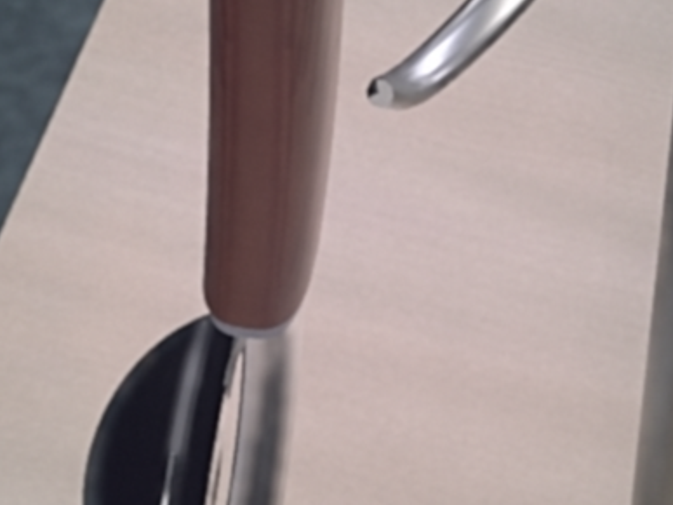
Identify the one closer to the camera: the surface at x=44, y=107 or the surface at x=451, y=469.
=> the surface at x=451, y=469
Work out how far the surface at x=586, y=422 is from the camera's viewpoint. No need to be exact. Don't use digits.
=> eighty-seven centimetres
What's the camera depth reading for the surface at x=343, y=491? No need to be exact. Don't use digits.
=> eighty-six centimetres
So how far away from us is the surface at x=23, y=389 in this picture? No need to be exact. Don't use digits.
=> eighty-seven centimetres
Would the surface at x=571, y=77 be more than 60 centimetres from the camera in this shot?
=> yep
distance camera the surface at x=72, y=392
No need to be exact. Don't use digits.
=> eighty-seven centimetres
